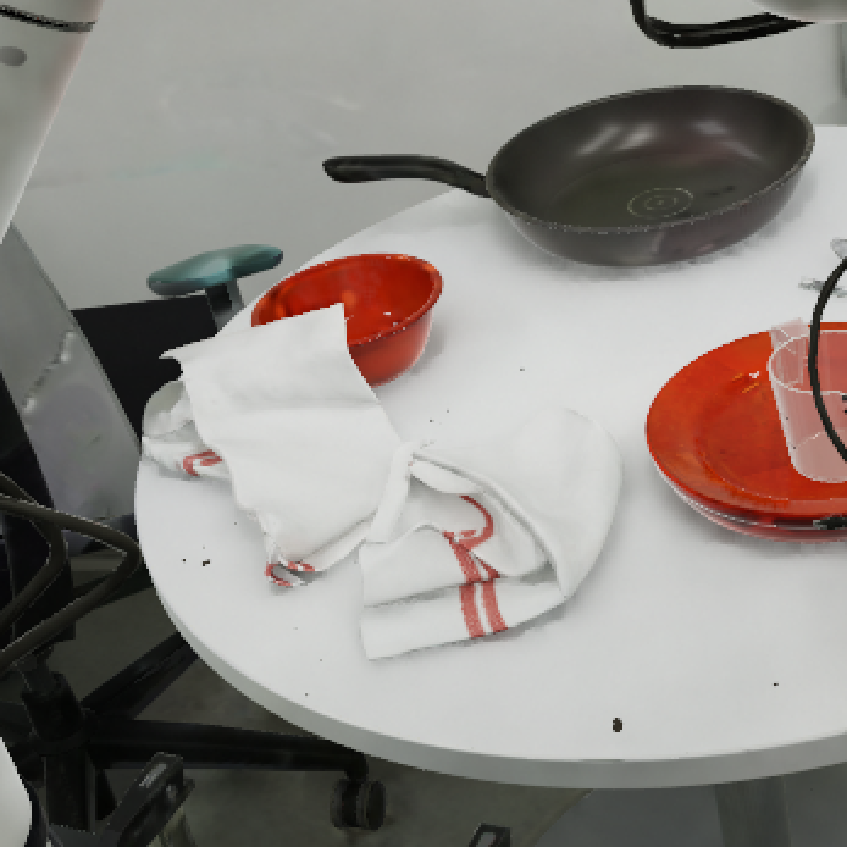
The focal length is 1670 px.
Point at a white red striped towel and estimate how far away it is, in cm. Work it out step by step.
Pixel: (450, 508)
Edge pixels: (359, 558), (619, 497)
Apparent size = √((619 − 359)² + (558 − 497)²) = 267 px
True size ≈ 19.1 cm
Distance from the camera = focal length × true size / apparent size = 1670 × 19.1 / 267 = 119.5 cm
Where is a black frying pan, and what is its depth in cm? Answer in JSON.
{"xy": [711, 140], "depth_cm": 170.0}
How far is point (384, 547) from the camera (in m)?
1.15
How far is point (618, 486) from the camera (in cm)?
121.7
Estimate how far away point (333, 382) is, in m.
1.34
